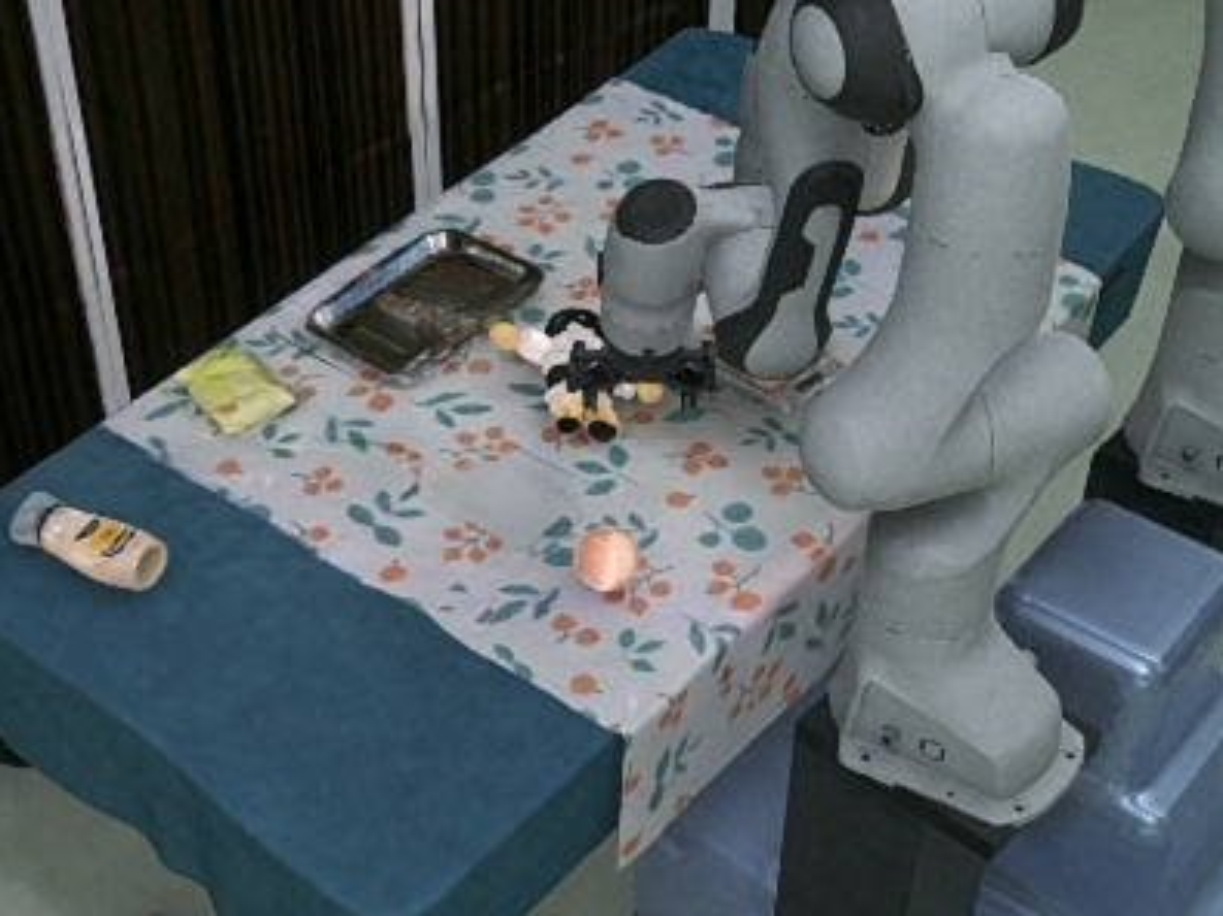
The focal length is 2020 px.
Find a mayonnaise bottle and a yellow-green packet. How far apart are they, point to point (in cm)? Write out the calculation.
Mayonnaise bottle: at (60, 536), depth ≈ 200.7 cm
Yellow-green packet: at (243, 382), depth ≈ 222.0 cm
Difference in the image plane ≈ 23.1 cm
Depth difference = 222.0 - 200.7 = 21.3 cm
Straight-line distance = sqrt(difference in the image plane^2 + depth difference^2) = sqrt(23.1^2 + 21.3^2) = 31.4 cm
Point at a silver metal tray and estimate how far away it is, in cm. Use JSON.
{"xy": [450, 311], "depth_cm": 231.8}
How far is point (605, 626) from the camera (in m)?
1.93
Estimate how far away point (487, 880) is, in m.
1.76
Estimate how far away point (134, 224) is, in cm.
266.8
